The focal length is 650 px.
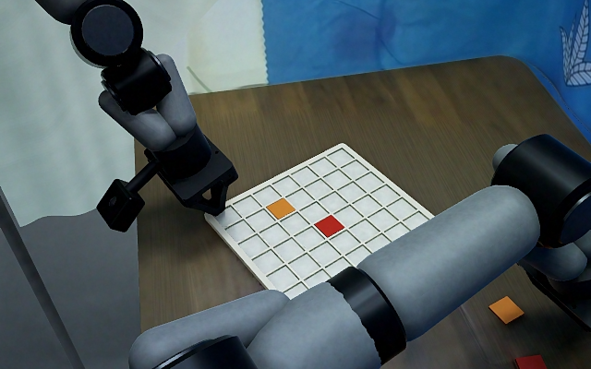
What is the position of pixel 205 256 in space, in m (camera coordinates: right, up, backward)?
(-0.103, -0.083, -0.749)

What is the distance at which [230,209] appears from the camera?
796 millimetres

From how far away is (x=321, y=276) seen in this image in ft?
2.35

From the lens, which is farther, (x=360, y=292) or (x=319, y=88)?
(x=319, y=88)

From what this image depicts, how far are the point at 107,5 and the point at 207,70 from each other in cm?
37.8

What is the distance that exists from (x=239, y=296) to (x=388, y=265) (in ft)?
1.07

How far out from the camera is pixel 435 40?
993 millimetres

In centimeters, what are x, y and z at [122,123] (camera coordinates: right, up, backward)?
(-17.3, 6.1, -65.2)

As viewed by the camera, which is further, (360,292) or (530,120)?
(530,120)

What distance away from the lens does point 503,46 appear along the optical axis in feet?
3.36

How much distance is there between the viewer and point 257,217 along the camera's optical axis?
0.79 meters

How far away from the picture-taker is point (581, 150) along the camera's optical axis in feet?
2.82

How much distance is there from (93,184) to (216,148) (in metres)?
0.40

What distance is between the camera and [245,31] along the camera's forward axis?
36.40 inches

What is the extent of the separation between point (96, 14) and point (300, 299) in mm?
339

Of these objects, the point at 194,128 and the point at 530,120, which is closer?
the point at 194,128

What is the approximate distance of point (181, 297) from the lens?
0.71m
